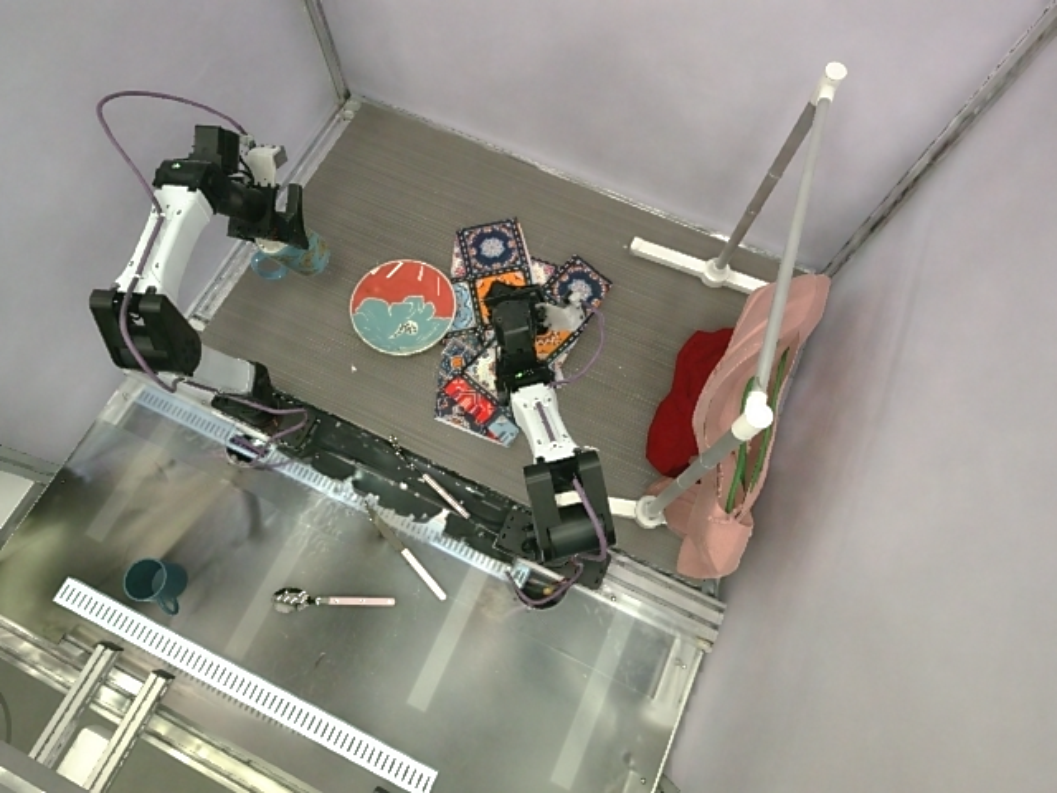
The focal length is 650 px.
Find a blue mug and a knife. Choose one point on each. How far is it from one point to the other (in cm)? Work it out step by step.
Blue mug: pixel (304, 258), depth: about 118.7 cm
Knife: pixel (377, 521), depth: about 118.5 cm
Offset in the image plane: about 49.9 cm
Depth offset = 118.7 - 118.5 = 0.2 cm
Distance = sqrt(offset in the image plane^2 + depth offset^2) = sqrt(49.9^2 + 0.2^2) = 49.9 cm
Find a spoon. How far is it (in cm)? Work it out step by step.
Position in the image: (289, 600)
Edge pixels: (270, 599), (394, 599)
Apparent span = 394 - 270 = 124 px
Physical span: about 21.4 cm
Distance from the camera = focal length * physical span / apparent span = 650 * 21.4 / 124 = 112.2 cm
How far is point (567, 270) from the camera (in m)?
1.36
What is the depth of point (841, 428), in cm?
95.6
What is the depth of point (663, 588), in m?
1.16
